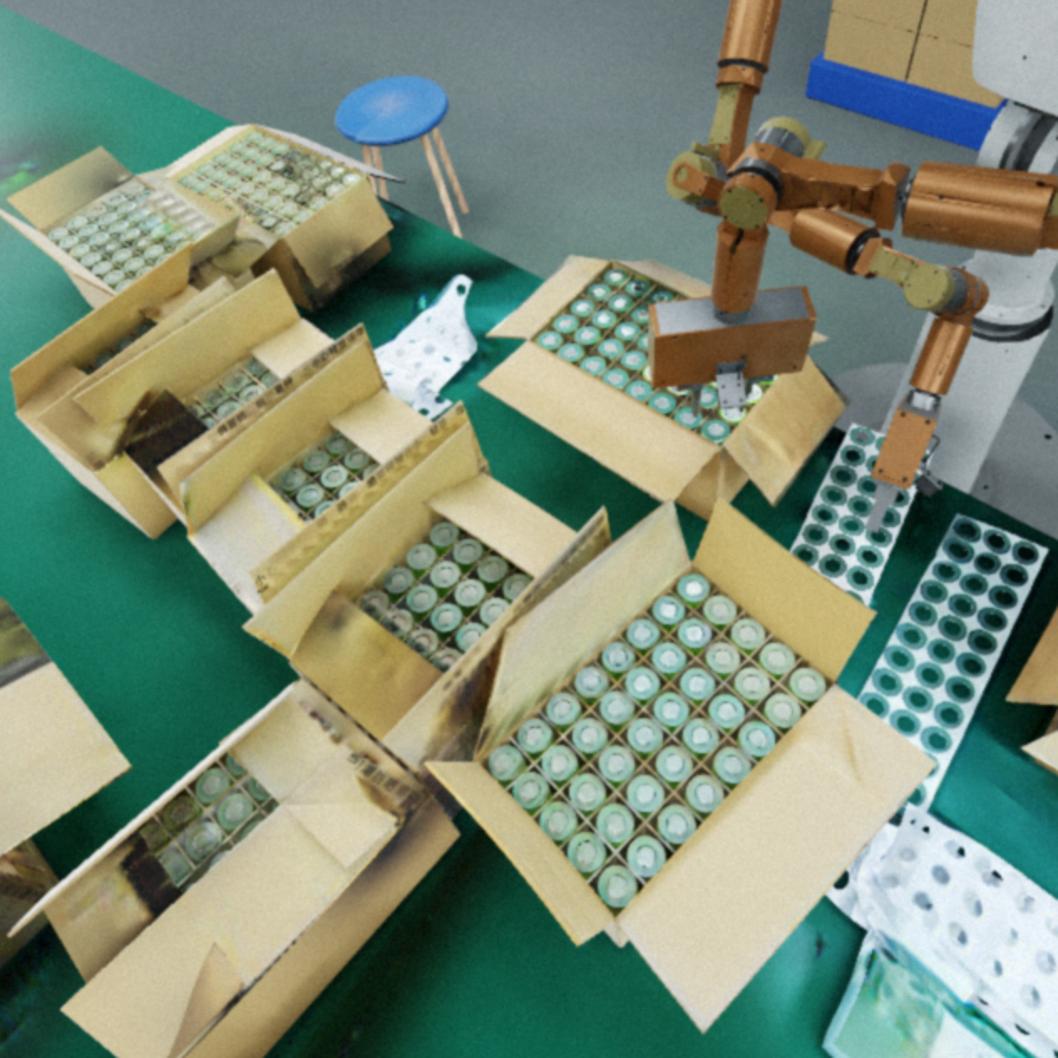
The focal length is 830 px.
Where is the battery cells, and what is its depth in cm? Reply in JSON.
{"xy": [643, 638], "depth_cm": 82.7}
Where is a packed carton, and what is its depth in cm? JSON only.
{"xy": [374, 822], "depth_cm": 73.6}
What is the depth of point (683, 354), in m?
0.828
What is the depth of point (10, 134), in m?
1.839
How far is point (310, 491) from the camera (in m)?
0.978
